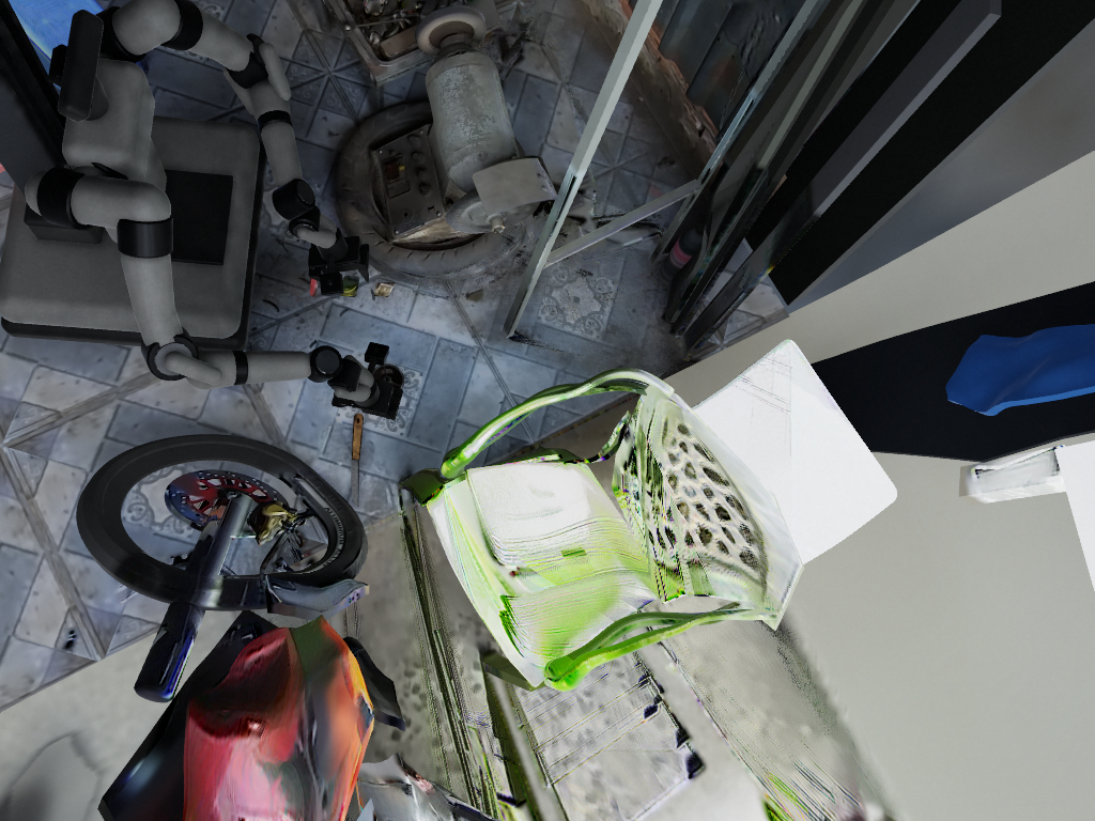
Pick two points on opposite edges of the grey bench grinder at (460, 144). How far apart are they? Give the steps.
Physical span ~ 45.4 cm
Opposite edges: (437, 9), (476, 232)
Span in pixels = sqrt((476 - 437)**2 + (232 - 9)**2) = 226 px
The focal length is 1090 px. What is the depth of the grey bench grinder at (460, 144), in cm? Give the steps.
Distance = focal length * physical span / span in pixels = 1090 * 45.4 / 226 = 219.0 cm
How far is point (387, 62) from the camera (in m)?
2.374
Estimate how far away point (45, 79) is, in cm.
179.5
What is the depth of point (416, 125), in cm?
250.6
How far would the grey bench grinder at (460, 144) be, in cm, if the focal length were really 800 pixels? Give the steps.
Distance = focal length * physical span / span in pixels = 800 * 45.4 / 226 = 160.7 cm
